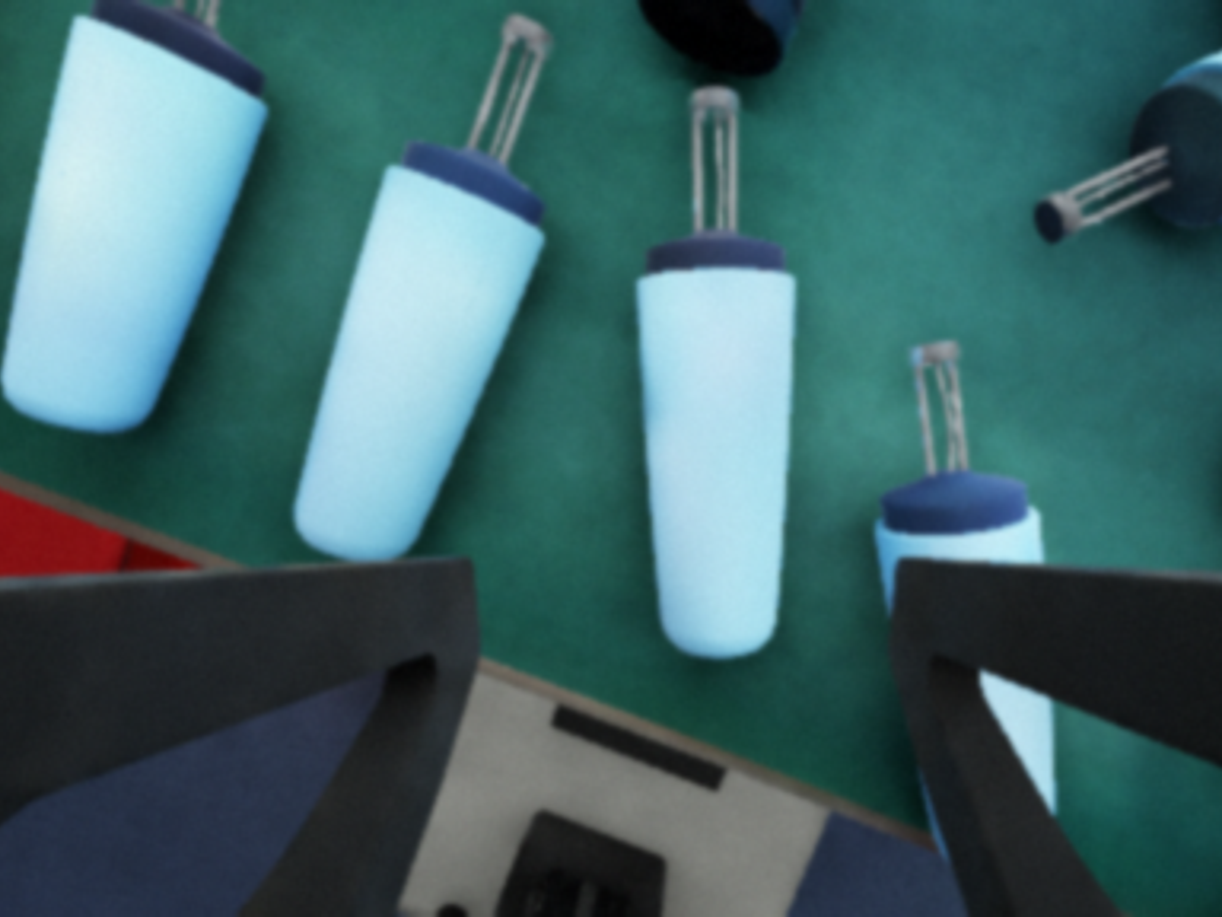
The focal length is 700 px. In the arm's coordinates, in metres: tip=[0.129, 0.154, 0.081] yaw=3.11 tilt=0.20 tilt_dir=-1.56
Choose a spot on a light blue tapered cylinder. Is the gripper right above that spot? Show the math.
Light blue tapered cylinder: at (141, 272)
Where the gripper would land: (690, 530)
Offset right in the image ≈ -0.122 m
Offset up in the image ≈ 0.057 m
Image right, in the arm's axes = (cos(yaw), sin(yaw)) = (cos(3.11), sin(3.11)) = (-1.000, 0.032)
Image up, in the arm's axes = (-sin(yaw), cos(yaw)) = (-0.032, -1.000)
Move = offset right × image right + offset up × image up = -0.122 × (-1.000, 0.032) + 0.057 × (-0.032, -1.000) = (0.120, -0.061) m
Goal = tip + move = (0.129, 0.154) + (0.120, -0.061) = (0.249, 0.093) m
Distance to move = √(0.120² + (-0.061)²) = 0.135 m
Lined up (within 0.02 m)? 0.135 ≥ 0.02, so no
